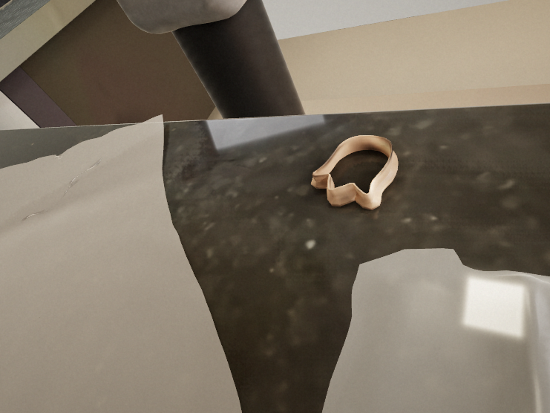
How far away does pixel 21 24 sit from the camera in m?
1.098

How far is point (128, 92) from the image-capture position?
1.494 m

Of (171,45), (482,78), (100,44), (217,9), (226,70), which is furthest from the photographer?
(171,45)

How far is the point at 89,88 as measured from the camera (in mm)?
1349

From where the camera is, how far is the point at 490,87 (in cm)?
143.8

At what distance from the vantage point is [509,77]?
1.433m

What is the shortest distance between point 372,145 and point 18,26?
1298 mm

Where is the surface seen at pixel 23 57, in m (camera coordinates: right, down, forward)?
(-0.770, -0.457, 1.110)

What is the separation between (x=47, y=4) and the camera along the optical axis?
3.789 ft

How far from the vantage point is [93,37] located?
52.92 inches

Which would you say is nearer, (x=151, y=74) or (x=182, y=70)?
(x=151, y=74)

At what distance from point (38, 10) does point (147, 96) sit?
0.498m

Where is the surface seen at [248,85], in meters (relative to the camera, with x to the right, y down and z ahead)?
(-0.038, -0.170, 0.514)

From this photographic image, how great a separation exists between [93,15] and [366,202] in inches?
59.51

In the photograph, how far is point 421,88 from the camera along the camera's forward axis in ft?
5.183

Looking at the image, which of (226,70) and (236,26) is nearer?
(236,26)

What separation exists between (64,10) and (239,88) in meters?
1.060
